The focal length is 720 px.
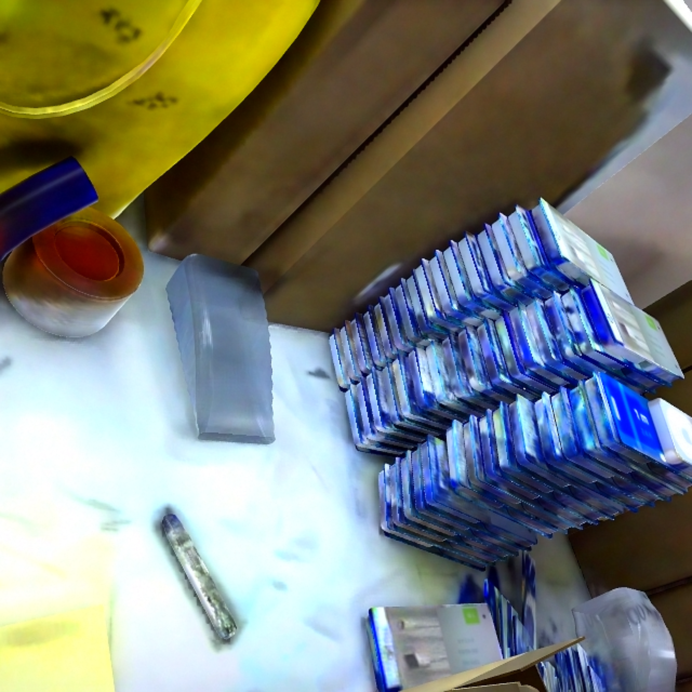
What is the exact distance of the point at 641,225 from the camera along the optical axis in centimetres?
100.8

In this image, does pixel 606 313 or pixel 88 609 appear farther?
pixel 606 313

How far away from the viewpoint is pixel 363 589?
24.44 inches

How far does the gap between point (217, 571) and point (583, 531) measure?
1.696 feet

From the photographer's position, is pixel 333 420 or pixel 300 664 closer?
pixel 300 664

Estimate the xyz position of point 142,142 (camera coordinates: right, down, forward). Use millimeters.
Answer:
(-145, -145, 509)

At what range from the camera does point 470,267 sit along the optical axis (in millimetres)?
646

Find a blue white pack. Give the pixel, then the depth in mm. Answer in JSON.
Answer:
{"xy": [673, 449], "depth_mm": 610}

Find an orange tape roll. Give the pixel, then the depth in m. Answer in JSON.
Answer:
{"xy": [47, 277], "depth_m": 0.502}

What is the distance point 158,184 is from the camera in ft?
2.180

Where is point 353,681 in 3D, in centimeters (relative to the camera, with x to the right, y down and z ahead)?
(0.6, 26.4, 56.4)

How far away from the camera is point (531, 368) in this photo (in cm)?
63.4

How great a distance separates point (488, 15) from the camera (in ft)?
1.686

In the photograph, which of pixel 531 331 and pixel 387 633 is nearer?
pixel 387 633

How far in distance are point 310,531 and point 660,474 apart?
0.309m

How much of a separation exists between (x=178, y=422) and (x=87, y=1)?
30.9 cm

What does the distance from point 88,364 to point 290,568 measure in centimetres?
22.7

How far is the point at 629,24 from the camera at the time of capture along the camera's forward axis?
514 millimetres

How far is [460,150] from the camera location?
0.576 m
